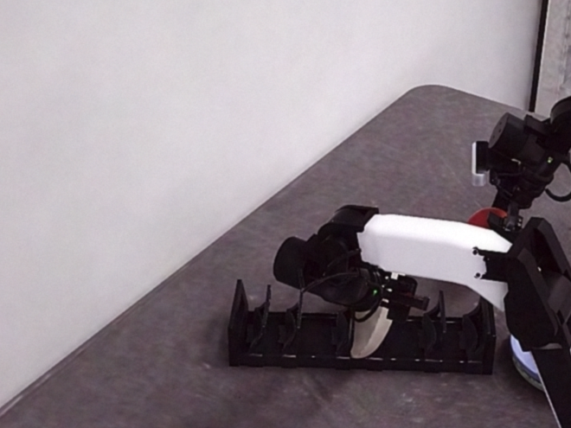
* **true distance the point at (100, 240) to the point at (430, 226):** 2 feet
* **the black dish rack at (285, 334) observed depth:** 6 feet
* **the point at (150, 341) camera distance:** 6 feet
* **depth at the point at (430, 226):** 4 feet
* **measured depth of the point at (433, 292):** 6 feet
